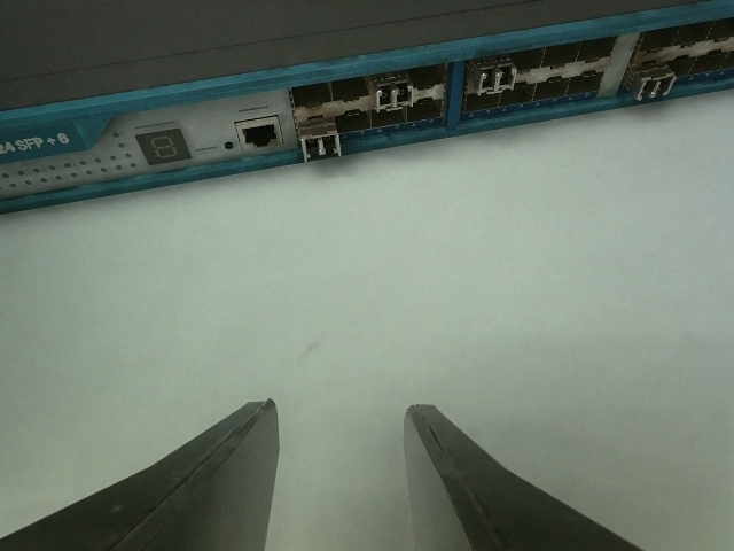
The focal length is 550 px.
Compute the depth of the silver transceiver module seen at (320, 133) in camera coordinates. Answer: Around 205 millimeters
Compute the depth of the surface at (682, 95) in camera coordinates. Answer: Around 238 millimeters
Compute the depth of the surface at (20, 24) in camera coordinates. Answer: Around 212 millimeters
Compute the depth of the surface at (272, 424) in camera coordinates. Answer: Around 101 millimeters
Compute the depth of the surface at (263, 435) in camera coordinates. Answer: Around 93 millimeters
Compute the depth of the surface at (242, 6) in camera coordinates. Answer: Around 214 millimeters
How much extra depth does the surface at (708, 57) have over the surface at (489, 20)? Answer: Around 35 millimeters
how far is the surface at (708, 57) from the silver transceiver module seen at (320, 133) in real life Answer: Around 171 millimeters
